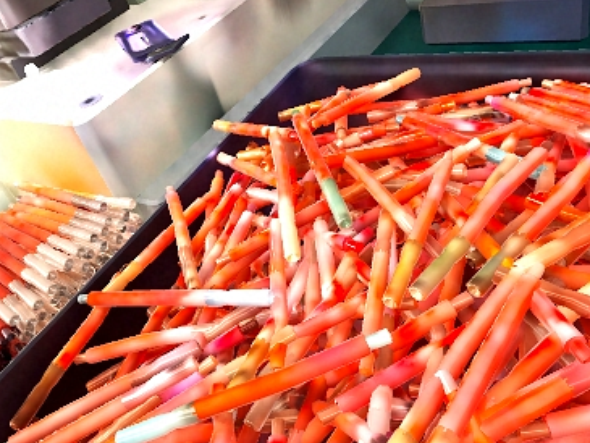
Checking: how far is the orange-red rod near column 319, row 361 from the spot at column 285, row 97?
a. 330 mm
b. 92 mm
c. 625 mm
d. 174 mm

d

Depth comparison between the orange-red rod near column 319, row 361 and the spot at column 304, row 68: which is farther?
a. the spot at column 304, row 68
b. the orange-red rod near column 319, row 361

a

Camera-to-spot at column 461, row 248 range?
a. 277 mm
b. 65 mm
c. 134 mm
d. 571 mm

c

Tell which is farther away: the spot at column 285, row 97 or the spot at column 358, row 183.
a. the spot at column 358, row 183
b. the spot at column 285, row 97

b

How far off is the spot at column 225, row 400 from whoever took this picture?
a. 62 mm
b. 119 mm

b

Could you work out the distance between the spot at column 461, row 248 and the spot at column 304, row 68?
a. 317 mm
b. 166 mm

b

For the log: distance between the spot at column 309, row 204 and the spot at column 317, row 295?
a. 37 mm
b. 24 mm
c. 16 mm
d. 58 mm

a

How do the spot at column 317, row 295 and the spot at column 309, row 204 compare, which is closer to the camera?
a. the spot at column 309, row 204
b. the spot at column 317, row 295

b

